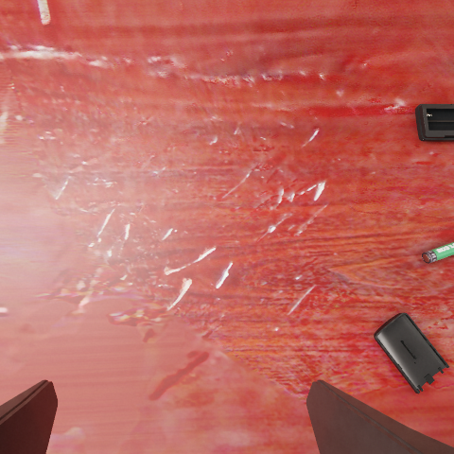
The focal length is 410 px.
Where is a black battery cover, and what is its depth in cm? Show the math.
Pixel: (410, 350)
Edge pixels: (386, 321), (434, 381)
Size in pixels = sqrt((434 - 386)^2 + (381 - 321)^2) = 77 px
Actual size: about 6.2 cm
Depth = focal length * actual size / size in pixels = 410 * 6.2 / 77 = 33.0 cm
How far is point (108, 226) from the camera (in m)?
0.363
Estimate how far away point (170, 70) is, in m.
0.395
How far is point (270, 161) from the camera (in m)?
0.379
